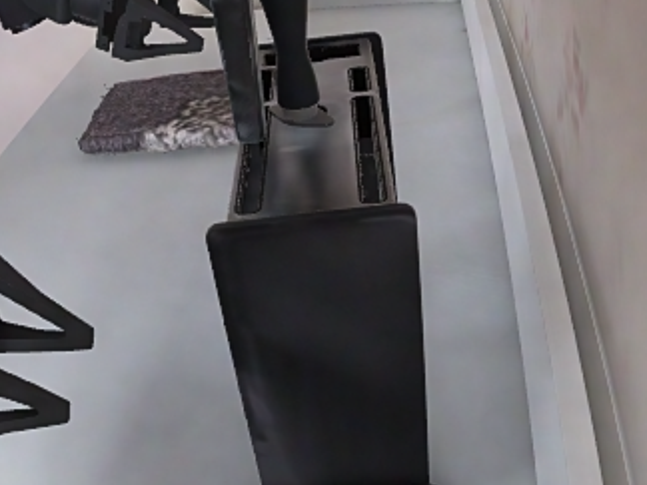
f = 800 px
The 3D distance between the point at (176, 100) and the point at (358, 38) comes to 445 millimetres.
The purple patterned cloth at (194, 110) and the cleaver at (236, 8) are 523 millimetres apart.
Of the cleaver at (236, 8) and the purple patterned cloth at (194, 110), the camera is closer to the cleaver.
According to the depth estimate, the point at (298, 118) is 394 millimetres from the camera.
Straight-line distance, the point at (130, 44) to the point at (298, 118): 389 millimetres.
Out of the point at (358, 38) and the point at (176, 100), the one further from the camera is the point at (176, 100).
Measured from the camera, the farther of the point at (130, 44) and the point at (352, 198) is the point at (130, 44).
